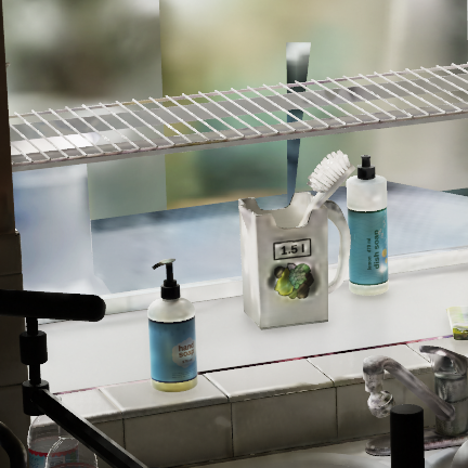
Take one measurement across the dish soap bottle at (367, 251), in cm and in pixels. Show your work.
Physical span: about 17.9 cm
Edges: (366, 180), (369, 295)
Span in pixels = sqrt((369 - 366)^2 + (295 - 180)^2) = 115 px
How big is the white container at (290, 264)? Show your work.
Physical span: about 19.6 cm
Edges: (293, 195), (299, 324)
Span in pixels = sqrt((299 - 293)^2 + (324 - 195)^2) = 129 px
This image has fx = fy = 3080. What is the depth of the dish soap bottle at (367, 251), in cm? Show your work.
Distance from the camera = focal length * physical span / span in pixels = 3080 * 17.9 / 115 = 479.4 cm
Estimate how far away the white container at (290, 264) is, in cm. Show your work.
Distance from the camera = focal length * physical span / span in pixels = 3080 * 19.6 / 129 = 468.0 cm
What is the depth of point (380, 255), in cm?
464.8
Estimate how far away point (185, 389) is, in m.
4.267
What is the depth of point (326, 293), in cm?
453.3
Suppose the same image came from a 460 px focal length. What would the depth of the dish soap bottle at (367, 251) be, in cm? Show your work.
Distance from the camera = focal length * physical span / span in pixels = 460 * 17.9 / 115 = 71.6 cm
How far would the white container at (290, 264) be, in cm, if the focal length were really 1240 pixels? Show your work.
Distance from the camera = focal length * physical span / span in pixels = 1240 * 19.6 / 129 = 188.4 cm
